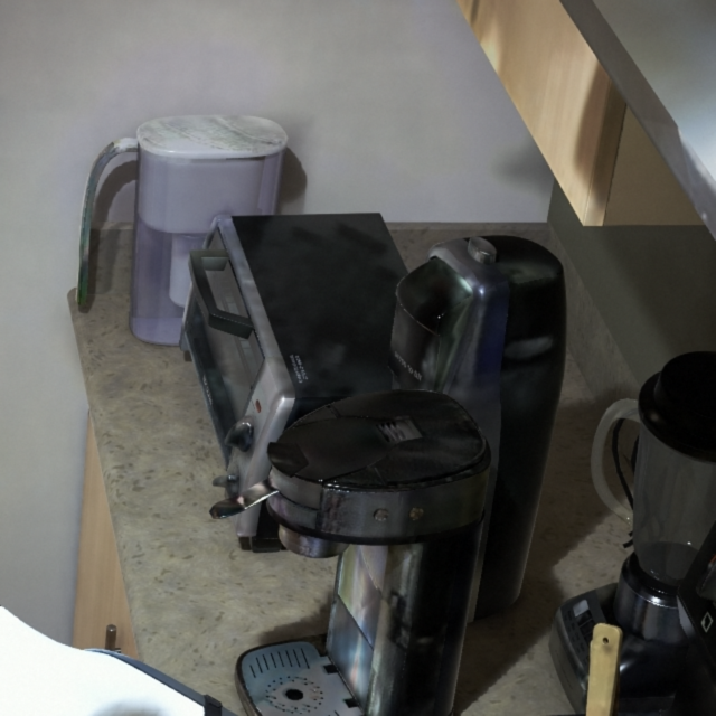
Between the coffee maker @ (377, 473) and the pitcher lid @ (172, 141), the distance is 0.73 m.
Relative to the camera, the pitcher lid @ (172, 141) sits at a depth of 2.74 m.
The wooden spatula @ (602, 705) sits 1.97 m from the camera.
